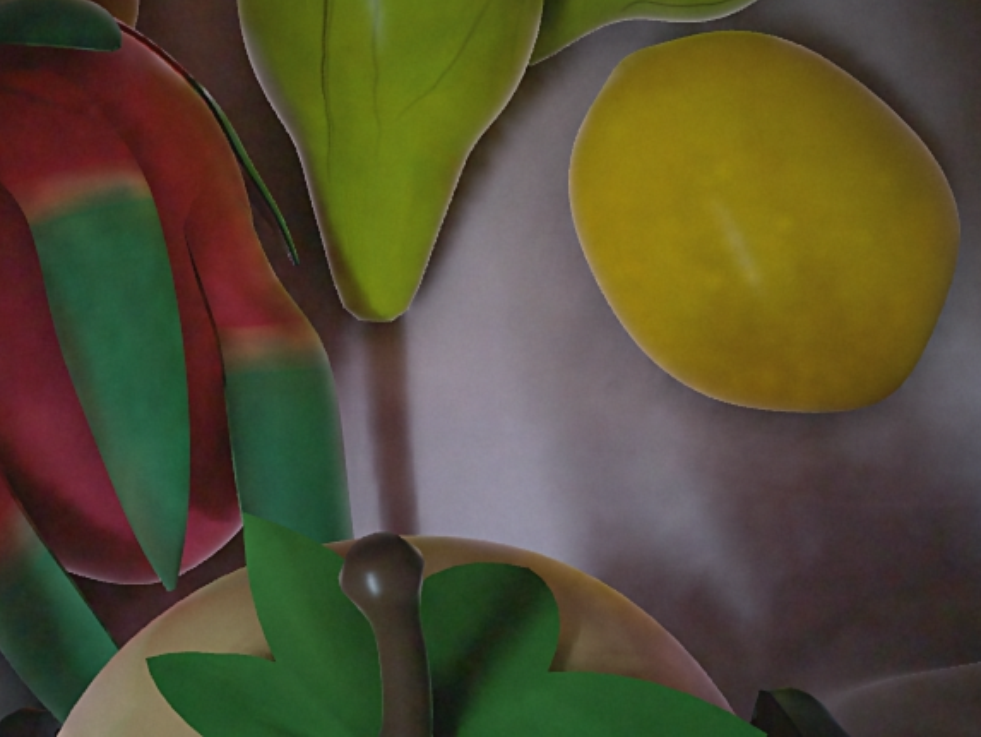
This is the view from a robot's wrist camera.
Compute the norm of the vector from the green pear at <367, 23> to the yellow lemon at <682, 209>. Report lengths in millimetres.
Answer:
67 mm
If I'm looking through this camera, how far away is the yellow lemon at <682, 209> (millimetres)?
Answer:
199 mm
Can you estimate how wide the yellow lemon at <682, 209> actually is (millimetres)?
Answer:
71 mm
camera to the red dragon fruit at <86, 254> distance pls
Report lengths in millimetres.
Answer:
172 mm
